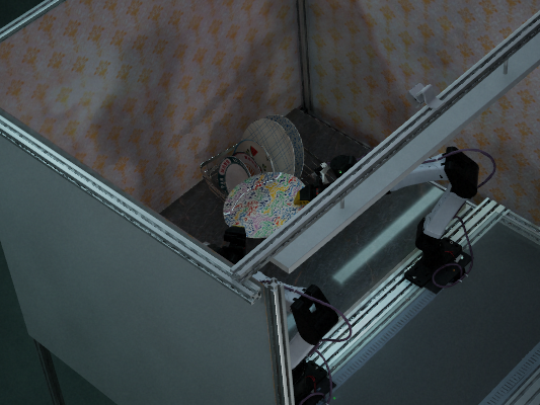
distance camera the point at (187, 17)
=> Approximately 13.0 feet.
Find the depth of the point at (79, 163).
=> It's about 10.3 feet away.
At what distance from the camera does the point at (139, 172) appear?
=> About 13.6 feet.
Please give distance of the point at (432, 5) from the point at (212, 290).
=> Somewhere around 4.3 feet.
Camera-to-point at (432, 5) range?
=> Somewhere near 12.8 feet.
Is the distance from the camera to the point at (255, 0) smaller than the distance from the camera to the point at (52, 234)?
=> no
